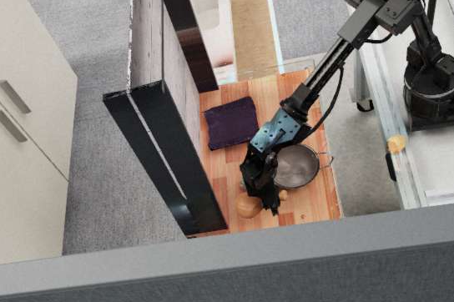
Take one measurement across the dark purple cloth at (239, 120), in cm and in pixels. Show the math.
Actual size ≈ 10.2 cm
Edges: (208, 128), (256, 116)
Apparent size = √((256 − 208)² + (128 − 116)²) = 49 px
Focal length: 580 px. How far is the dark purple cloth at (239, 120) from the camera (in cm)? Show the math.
Distance from the camera = focal length × actual size ÷ apparent size = 580 × 10.2 ÷ 49 = 120.7 cm
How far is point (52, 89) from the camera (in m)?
1.886
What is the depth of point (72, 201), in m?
1.919
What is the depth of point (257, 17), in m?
1.492
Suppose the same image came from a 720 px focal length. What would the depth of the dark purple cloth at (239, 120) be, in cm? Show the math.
Distance from the camera = focal length × actual size ÷ apparent size = 720 × 10.2 ÷ 49 = 149.9 cm
